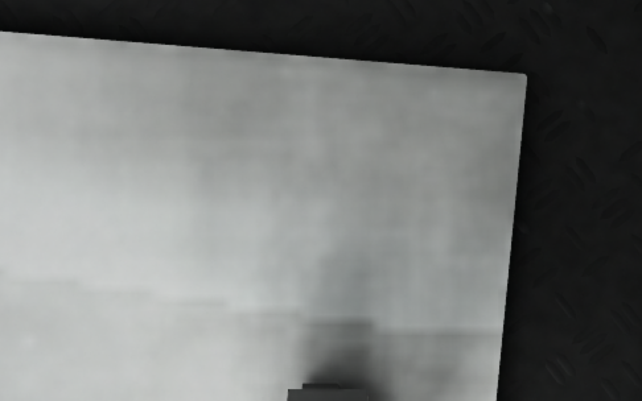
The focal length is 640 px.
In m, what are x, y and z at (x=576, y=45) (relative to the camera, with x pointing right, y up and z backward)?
(0.044, 0.027, -0.112)

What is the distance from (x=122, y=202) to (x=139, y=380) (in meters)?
0.030

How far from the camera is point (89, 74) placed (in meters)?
0.104

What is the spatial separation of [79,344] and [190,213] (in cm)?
2.9

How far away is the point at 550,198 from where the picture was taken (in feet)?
0.376

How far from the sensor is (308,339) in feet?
0.357

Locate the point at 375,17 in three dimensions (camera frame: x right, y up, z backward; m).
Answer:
(0.010, 0.032, -0.111)

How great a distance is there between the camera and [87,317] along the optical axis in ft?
0.354

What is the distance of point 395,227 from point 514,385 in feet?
0.123

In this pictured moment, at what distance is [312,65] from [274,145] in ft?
0.048

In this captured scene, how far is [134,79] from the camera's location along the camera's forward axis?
10.5cm

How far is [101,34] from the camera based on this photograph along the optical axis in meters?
0.111

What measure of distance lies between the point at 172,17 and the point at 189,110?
0.019 metres

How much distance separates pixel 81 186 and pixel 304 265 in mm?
39

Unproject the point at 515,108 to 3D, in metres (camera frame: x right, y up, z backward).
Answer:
(0.032, 0.015, -0.106)

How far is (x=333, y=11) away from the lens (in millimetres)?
111

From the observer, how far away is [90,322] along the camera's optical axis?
4.25 inches

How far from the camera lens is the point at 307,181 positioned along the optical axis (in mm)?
107
